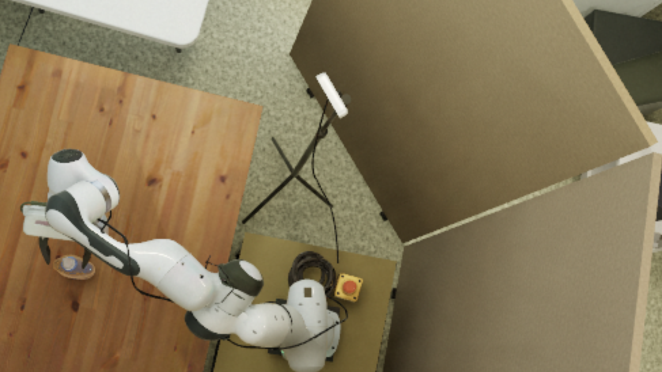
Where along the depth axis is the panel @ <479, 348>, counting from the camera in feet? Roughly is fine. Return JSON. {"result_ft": 7}
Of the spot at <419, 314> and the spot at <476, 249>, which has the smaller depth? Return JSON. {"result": "spot at <476, 249>"}
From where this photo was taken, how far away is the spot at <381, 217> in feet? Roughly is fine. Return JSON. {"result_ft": 11}
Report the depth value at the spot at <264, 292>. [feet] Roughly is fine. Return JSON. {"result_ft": 9}
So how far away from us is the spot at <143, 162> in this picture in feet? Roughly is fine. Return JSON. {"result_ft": 8}
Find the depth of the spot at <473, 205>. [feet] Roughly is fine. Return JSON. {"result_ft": 8}
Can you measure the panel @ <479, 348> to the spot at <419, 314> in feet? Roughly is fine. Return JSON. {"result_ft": 2}
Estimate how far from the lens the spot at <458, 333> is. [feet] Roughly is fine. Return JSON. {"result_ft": 8}
